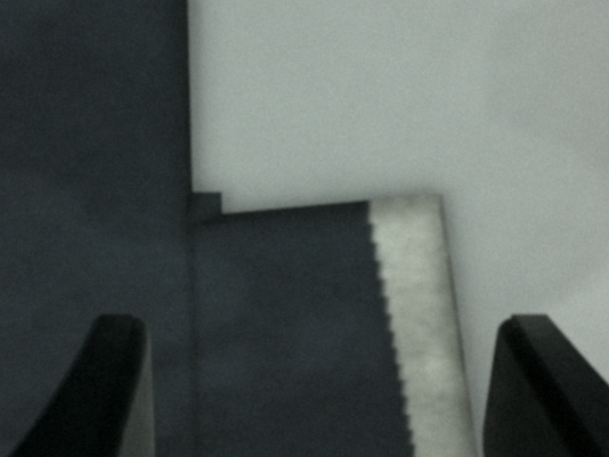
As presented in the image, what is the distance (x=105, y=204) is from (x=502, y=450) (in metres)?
0.124

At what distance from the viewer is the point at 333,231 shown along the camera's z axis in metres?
0.254

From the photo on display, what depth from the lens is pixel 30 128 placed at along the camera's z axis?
0.782ft

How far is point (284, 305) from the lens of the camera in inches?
10.42

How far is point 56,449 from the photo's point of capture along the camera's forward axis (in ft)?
0.388

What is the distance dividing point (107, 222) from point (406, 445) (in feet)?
0.297

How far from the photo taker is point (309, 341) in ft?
0.886

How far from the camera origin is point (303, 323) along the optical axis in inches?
10.53

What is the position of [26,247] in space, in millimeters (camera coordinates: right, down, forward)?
(-58, 4, 254)

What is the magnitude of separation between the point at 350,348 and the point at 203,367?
33mm

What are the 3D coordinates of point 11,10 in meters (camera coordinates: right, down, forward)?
(-0.054, -0.040, 0.224)

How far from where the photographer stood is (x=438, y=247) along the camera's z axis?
0.258 metres

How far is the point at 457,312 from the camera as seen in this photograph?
0.883 ft

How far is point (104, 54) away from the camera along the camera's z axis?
230 millimetres

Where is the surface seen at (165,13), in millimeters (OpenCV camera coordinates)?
(-26, -40, 226)

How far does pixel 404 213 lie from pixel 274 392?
5.5cm
